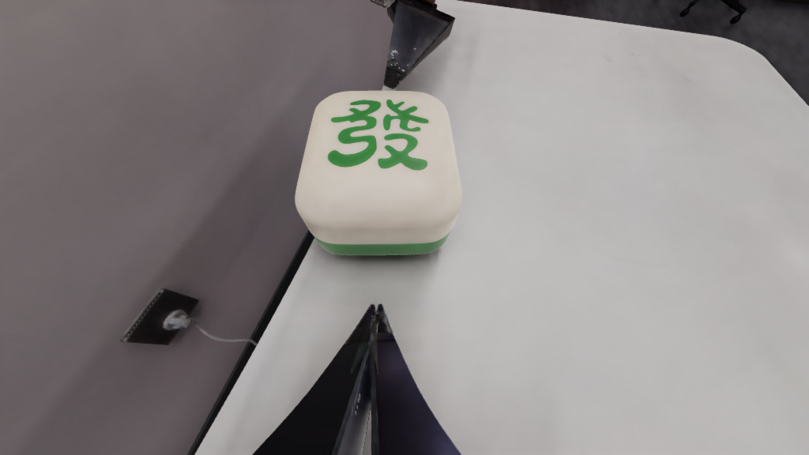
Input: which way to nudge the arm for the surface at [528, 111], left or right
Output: Right.
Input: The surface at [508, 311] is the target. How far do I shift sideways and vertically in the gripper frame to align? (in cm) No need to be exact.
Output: Right: 8 cm, then down: 3 cm.
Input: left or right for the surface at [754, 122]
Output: Right.
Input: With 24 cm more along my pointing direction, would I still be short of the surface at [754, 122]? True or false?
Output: False.
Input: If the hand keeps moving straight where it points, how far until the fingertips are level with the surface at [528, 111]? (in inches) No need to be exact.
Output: 7 in.
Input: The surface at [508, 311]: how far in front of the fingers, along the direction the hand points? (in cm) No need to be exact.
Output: 3 cm.
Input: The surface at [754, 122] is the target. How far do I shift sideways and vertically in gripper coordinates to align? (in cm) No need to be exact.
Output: Right: 36 cm, then up: 6 cm.
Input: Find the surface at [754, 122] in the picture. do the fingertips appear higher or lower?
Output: Lower.
